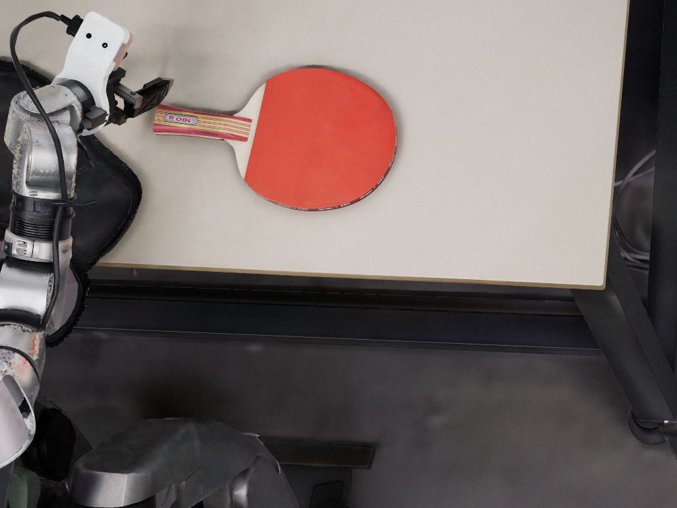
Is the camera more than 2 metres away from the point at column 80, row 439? yes
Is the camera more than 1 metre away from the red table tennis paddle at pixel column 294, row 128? yes
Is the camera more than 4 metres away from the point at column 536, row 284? no
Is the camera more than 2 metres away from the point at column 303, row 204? yes
